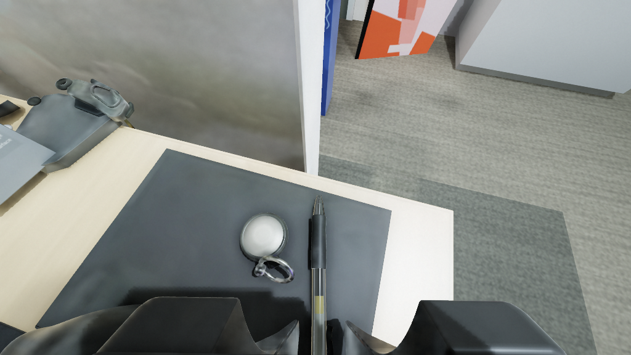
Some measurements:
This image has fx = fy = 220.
Which is farther from the spot the photo was taken from, the grey stand at x=41, y=133 or the round metallic disc at x=256, y=234?
the grey stand

Please tell me the depth of the point at x=470, y=269 as seen from the camera. (in cm)
87.7 cm

In terms of distance to the camera, which is greater: the point at x=579, y=258 or the black pen at x=319, y=261?
the point at x=579, y=258

